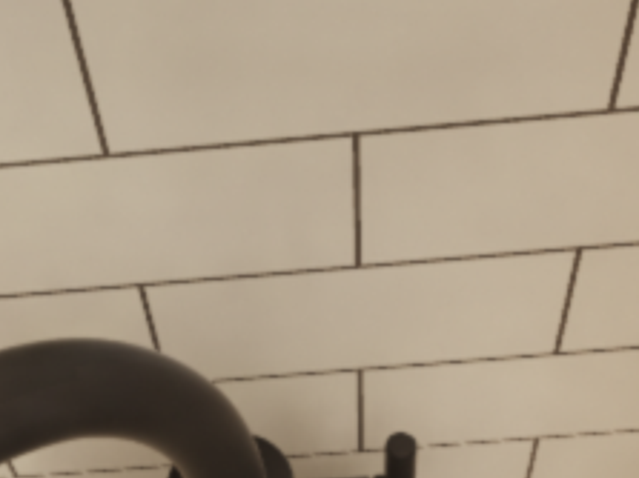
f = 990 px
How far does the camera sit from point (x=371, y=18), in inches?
7.2 inches
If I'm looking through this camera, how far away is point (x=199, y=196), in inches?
8.2 inches
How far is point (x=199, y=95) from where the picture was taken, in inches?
7.5 inches
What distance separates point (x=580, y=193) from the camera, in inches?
8.5 inches
